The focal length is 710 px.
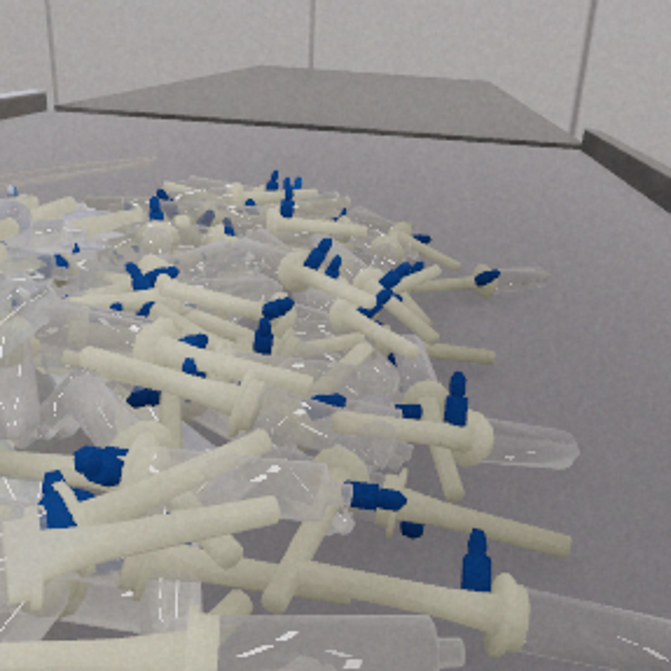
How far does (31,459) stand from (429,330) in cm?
17.2

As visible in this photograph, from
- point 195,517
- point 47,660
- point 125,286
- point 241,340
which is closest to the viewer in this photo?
point 47,660

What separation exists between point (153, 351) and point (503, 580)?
0.120m

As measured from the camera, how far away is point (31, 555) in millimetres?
132

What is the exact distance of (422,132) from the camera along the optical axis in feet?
3.543

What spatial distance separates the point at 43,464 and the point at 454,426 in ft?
0.386

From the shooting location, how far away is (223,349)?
0.763 feet

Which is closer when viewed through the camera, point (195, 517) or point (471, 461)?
point (195, 517)

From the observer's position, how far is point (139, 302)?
0.891ft

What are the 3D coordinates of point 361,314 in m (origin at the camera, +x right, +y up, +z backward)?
(0.011, 0.009, -0.296)

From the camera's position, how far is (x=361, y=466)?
0.650 feet

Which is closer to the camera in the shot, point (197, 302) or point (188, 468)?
point (188, 468)

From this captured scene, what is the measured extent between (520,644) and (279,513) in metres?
0.062

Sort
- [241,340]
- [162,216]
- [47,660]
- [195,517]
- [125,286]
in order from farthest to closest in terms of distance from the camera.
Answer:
1. [162,216]
2. [125,286]
3. [241,340]
4. [195,517]
5. [47,660]

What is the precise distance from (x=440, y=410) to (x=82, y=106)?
105.2 centimetres

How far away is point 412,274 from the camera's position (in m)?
0.361

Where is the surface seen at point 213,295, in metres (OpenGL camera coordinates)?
(-0.047, 0.015, -0.275)

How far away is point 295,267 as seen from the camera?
1.034ft

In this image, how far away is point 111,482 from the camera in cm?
16.8

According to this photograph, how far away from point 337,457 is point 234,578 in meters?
0.045

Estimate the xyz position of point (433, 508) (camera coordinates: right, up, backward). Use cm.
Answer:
(2.8, -5.0, -20.4)

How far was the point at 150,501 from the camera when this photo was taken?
6.26 inches

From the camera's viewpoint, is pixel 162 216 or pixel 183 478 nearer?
pixel 183 478
